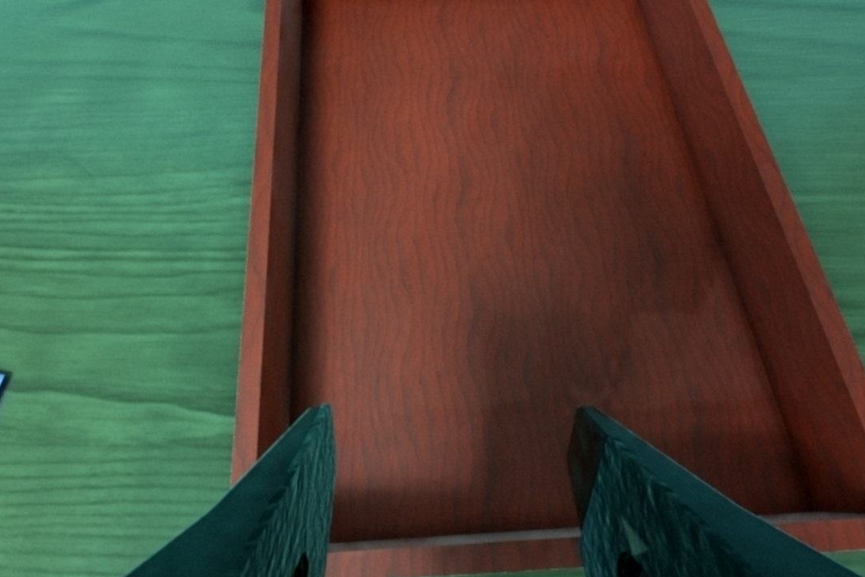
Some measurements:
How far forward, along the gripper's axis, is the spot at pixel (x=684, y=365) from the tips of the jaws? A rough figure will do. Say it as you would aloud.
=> Nine centimetres.
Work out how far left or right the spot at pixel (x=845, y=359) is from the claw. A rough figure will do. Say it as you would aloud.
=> Thirteen centimetres right.
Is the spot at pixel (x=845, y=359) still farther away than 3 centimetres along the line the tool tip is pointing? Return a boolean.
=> True
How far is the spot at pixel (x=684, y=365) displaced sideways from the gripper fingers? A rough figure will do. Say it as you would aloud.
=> Ten centimetres right.
